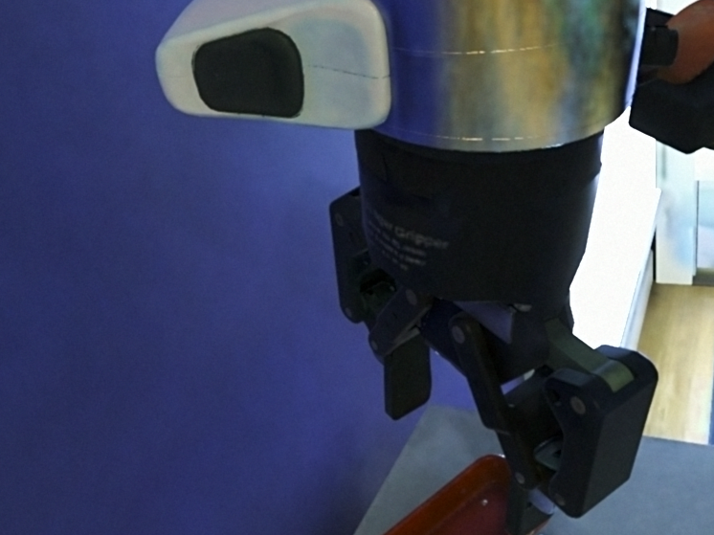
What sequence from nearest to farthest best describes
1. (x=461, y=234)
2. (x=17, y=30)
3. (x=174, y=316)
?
(x=461, y=234), (x=17, y=30), (x=174, y=316)

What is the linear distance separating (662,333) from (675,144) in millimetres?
1659

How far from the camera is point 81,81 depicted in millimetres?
292

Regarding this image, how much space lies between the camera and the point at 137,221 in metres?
0.321

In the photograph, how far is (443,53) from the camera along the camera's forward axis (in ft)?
0.608

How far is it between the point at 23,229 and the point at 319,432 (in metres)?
0.241

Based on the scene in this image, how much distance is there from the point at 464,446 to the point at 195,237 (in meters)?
0.233

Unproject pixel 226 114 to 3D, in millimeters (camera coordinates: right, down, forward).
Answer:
(-35, -41, 219)

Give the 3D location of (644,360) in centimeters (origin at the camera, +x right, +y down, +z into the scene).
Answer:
(8.7, 2.8, 23.8)

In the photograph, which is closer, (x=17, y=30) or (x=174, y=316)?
(x=17, y=30)

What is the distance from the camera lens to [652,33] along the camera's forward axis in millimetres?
214

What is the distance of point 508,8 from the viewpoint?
177 millimetres

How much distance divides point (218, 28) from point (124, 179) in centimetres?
12.4

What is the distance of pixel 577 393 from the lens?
0.757ft

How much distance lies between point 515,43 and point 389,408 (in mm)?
209

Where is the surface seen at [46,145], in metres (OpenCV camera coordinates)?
(-0.106, -0.041, 0.279)

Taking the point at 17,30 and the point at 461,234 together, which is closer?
the point at 461,234

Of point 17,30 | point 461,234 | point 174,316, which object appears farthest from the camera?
point 174,316

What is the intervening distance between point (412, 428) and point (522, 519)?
306 millimetres

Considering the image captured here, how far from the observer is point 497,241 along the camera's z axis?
0.734 ft

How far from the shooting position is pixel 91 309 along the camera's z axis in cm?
30.2

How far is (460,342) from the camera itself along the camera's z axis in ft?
0.878
